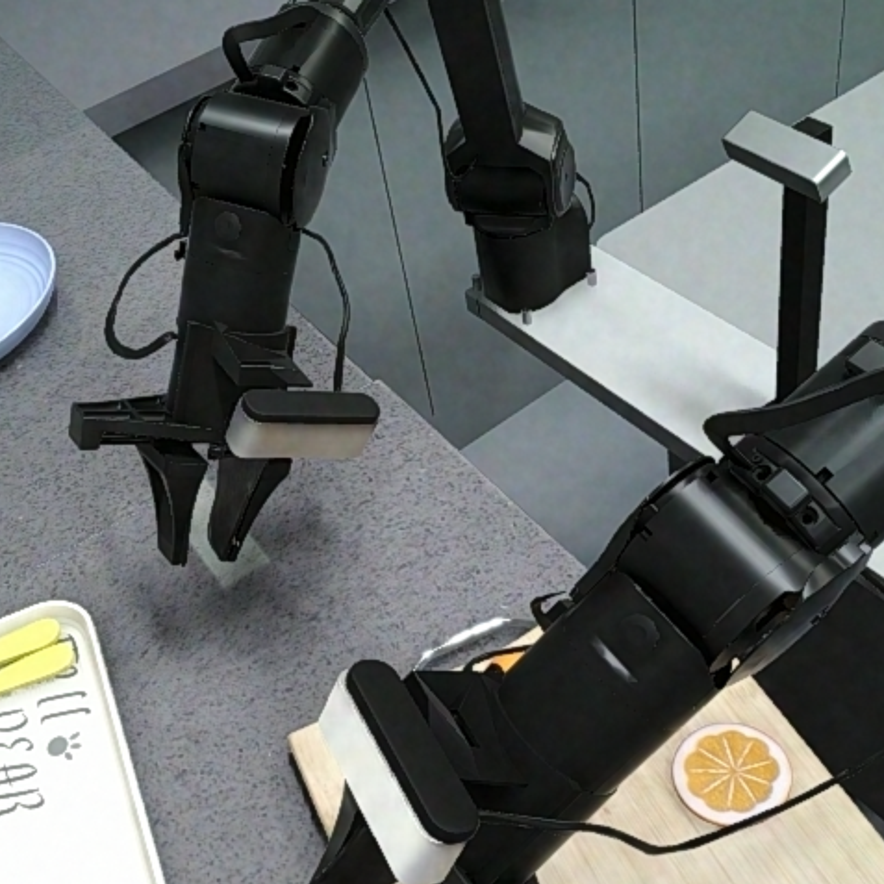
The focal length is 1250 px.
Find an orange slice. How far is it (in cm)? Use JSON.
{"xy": [725, 790], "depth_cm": 60.3}
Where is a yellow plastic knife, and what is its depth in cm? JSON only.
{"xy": [60, 658], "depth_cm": 76.0}
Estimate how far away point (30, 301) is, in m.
1.046
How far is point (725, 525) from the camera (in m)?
0.402
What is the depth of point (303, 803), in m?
0.670
